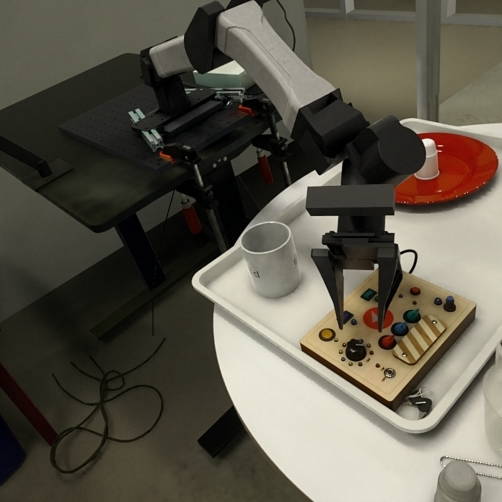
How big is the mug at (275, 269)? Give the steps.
Physical span ≈ 12.4 cm
Opposite edges: (260, 223), (284, 296)
Span in the image = √((284 - 260)² + (296 - 223)²) = 77 px
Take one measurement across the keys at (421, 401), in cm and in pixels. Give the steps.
Physical span ≈ 2.8 cm
Opposite edges: (412, 392), (429, 409)
Span in the image = √((429 - 412)² + (409 - 392)²) = 24 px
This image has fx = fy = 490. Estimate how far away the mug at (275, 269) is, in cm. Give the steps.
Depth = focal length × physical span / span in the image = 490 × 12.4 / 77 = 78.9 cm
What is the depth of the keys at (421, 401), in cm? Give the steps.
Depth = focal length × physical span / span in the image = 490 × 2.8 / 24 = 57.2 cm
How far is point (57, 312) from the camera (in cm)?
207.4
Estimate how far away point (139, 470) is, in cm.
142.0
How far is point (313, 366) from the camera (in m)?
0.632
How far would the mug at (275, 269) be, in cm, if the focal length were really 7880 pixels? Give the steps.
Depth = focal length × physical span / span in the image = 7880 × 12.4 / 77 = 1269.0 cm
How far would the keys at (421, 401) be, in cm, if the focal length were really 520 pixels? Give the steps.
Depth = focal length × physical span / span in the image = 520 × 2.8 / 24 = 60.7 cm
